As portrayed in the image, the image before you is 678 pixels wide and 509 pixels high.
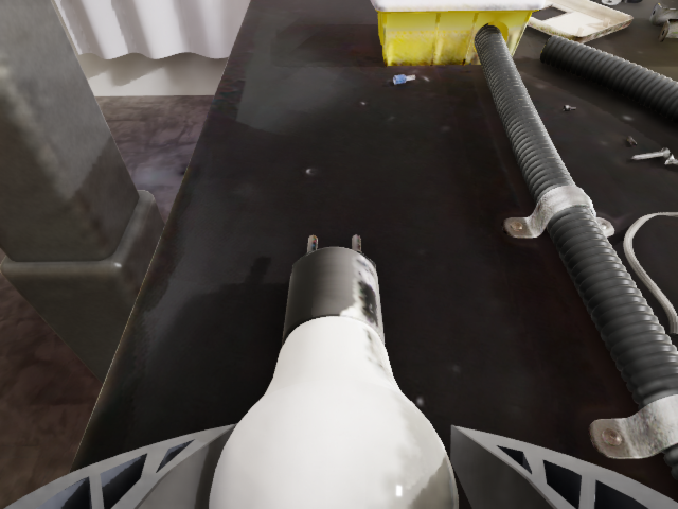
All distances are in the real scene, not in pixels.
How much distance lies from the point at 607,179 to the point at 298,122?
18.3 cm

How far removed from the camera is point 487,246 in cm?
20.8

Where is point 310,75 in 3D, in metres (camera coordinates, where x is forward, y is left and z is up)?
(0.323, 0.021, 0.131)

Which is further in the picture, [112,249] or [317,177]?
[112,249]

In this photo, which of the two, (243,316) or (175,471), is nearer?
(175,471)

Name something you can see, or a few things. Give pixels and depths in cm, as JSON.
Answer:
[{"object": "fixed grey conduit", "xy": [596, 285], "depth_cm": 17.2}, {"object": "short loose grey conduit", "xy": [641, 84], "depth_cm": 28.1}, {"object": "loose wire", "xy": [629, 233], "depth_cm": 20.5}]

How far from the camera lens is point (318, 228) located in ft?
0.713

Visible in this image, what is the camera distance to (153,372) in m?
0.166

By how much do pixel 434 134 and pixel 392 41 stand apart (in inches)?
3.72

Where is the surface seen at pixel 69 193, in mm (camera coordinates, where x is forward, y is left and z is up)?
(352, 216, 49)

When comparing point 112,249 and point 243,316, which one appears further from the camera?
point 112,249

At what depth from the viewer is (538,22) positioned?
36.6 cm

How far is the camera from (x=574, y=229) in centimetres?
19.0

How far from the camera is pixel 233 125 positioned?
27.9 cm

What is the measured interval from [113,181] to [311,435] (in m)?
0.400

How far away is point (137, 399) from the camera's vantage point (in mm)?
159

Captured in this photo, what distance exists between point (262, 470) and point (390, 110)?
0.250m

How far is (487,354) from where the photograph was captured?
17.0 centimetres
